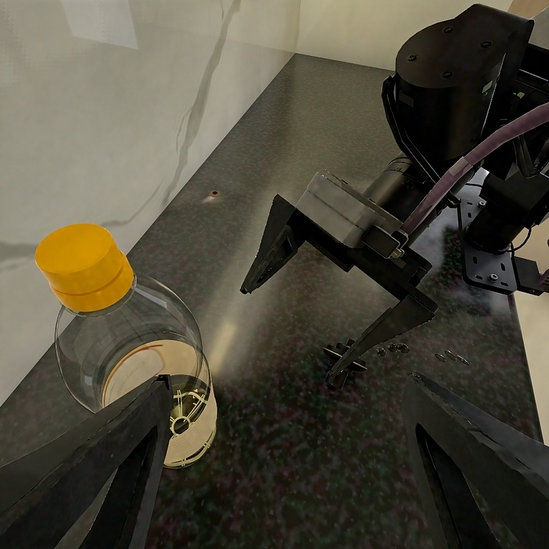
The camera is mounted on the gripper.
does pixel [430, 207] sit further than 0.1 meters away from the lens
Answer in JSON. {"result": true}
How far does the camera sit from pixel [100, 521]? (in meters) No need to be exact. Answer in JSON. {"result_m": 0.07}
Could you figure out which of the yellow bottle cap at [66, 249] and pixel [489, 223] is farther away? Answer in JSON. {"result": "pixel [489, 223]"}
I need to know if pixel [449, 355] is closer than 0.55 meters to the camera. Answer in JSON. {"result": true}
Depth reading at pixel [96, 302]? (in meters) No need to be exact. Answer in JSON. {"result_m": 0.13}
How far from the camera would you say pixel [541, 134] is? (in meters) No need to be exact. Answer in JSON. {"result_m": 0.23}
